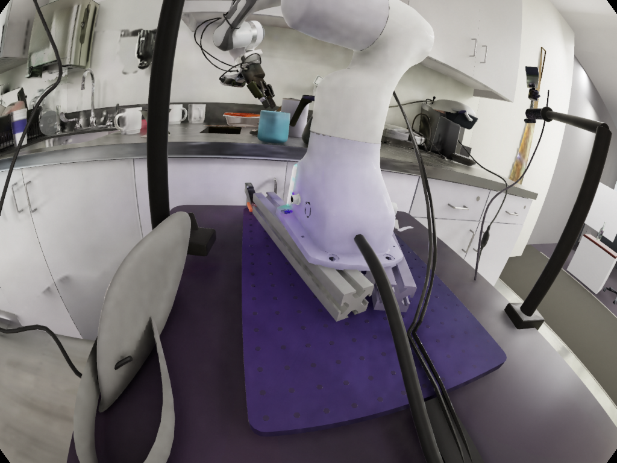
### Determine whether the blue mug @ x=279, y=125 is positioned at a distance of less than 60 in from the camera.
yep

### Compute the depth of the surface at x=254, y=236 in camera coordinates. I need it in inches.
17.2 in

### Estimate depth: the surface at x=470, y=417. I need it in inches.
7.0 in

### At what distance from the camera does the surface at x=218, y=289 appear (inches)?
12.8 in

